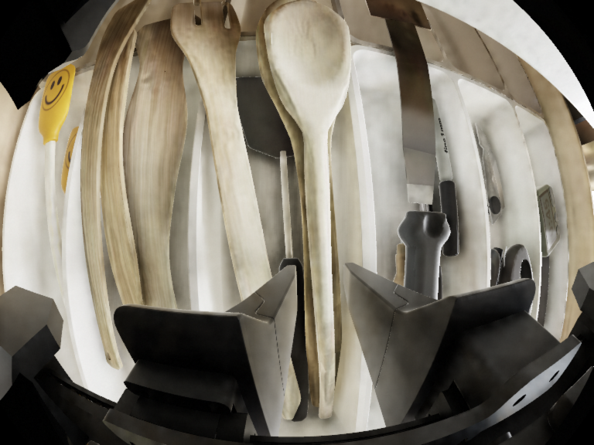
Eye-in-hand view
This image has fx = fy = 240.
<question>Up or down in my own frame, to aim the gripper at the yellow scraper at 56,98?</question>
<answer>Up</answer>
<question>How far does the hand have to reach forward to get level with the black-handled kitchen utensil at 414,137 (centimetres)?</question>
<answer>5.8 centimetres</answer>
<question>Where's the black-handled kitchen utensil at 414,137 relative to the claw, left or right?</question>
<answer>Right</answer>
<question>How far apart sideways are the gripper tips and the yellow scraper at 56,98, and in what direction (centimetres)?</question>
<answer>Left: 20.1 centimetres</answer>
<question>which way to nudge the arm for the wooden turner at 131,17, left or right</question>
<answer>Left</answer>
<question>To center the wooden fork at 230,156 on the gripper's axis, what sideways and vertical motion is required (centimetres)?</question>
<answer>Left: 4.4 centimetres; up: 5.4 centimetres</answer>
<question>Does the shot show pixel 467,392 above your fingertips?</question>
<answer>No</answer>
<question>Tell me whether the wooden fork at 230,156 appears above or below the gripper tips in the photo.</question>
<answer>Above</answer>
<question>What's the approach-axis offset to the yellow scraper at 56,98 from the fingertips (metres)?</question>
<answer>0.025 metres</answer>
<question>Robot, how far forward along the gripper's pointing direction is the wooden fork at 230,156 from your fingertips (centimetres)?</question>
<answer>2.2 centimetres</answer>
